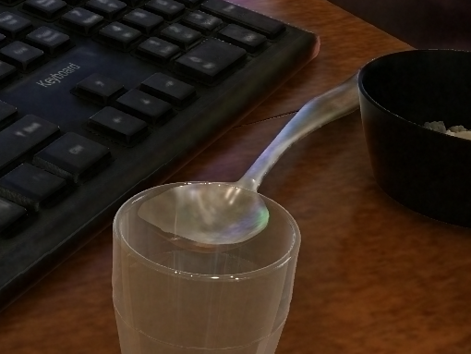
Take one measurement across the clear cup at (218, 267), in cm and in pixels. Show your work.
Actual size ≈ 4.8 cm
Endpoints: (112, 267), (295, 267)
Apparent size = 295 - 112 = 183 px
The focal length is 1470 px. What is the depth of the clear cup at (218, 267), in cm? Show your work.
Distance = focal length * actual size / apparent size = 1470 * 4.8 / 183 = 38.6 cm
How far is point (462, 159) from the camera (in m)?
0.517
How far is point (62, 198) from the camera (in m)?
0.507
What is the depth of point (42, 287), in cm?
47.8
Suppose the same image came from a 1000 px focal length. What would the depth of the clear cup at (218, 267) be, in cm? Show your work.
Distance = focal length * actual size / apparent size = 1000 * 4.8 / 183 = 26.2 cm
